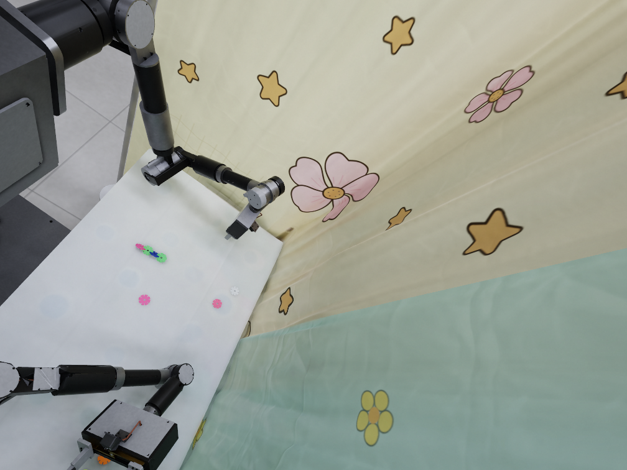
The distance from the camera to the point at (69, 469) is 471 mm.
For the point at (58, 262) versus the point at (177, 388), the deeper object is the point at (58, 262).
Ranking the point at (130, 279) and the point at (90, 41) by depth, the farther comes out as the point at (130, 279).
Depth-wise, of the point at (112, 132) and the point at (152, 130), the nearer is the point at (152, 130).
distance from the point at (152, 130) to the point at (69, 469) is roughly 729 mm
